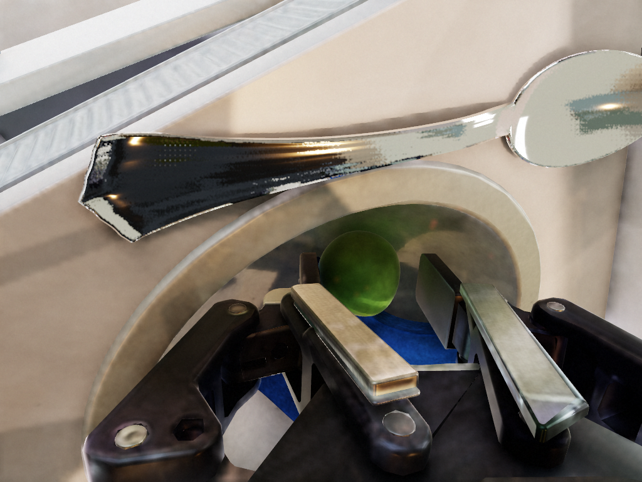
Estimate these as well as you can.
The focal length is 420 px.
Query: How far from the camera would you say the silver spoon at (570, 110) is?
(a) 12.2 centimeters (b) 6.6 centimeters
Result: (a)
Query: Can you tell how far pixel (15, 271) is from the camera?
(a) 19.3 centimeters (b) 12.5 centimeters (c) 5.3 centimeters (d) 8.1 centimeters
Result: (d)
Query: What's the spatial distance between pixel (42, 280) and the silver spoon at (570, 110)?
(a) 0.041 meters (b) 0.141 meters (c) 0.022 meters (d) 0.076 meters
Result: (b)
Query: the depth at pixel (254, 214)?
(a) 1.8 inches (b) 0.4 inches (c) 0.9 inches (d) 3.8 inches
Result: (d)
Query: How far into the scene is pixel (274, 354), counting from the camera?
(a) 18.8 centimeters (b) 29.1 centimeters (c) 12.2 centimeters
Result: (c)
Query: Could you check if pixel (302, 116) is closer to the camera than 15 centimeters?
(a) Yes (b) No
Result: (a)
